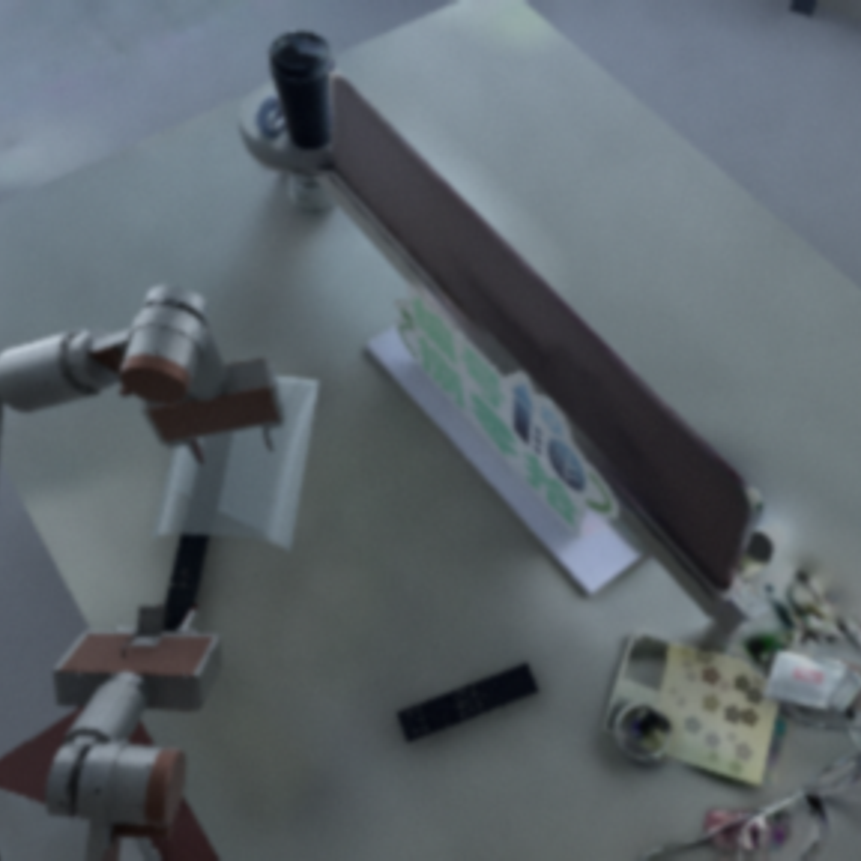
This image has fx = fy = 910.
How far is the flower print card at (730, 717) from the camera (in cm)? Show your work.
True span ≈ 13.8 cm
Edge pixels: (660, 702), (773, 727)
Span in the image = √((773 - 660)² + (727 - 702)²) = 116 px
Depth = focal length × true span / span in the image = 910 × 13.8 / 116 = 108.3 cm
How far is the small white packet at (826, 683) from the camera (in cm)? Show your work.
True span ≈ 11.1 cm
Edge pixels: (771, 675), (860, 689)
Span in the image = √((860 - 771)² + (689 - 675)²) = 90 px
Depth = focal length × true span / span in the image = 910 × 11.1 / 90 = 112.2 cm
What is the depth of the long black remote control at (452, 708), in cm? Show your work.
True span ≈ 17.0 cm
Edge pixels: (401, 728), (535, 677)
Span in the image = √((535 - 401)² + (728 - 677)²) = 143 px
Depth = focal length × true span / span in the image = 910 × 17.0 / 143 = 108.2 cm
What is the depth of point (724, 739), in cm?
108.0
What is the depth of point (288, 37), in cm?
123.2
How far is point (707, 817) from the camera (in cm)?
103.7
